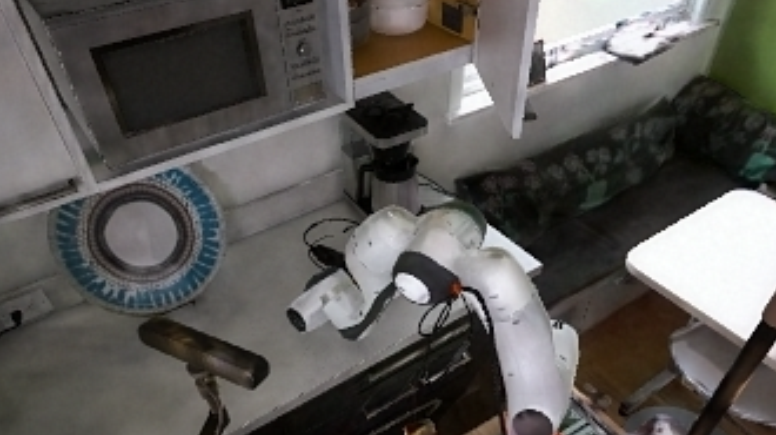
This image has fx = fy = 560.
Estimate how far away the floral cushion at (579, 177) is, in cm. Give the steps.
Actual span ~ 30.7 cm
Endpoints: (565, 141), (592, 208)
Span in pixels = sqrt((592 - 565)**2 + (208 - 141)**2) = 72 px
Distance = focal length * actual span / span in pixels = 560 * 30.7 / 72 = 238.8 cm
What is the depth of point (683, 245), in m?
1.939
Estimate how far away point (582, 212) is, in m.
2.418
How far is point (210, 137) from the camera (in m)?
1.131
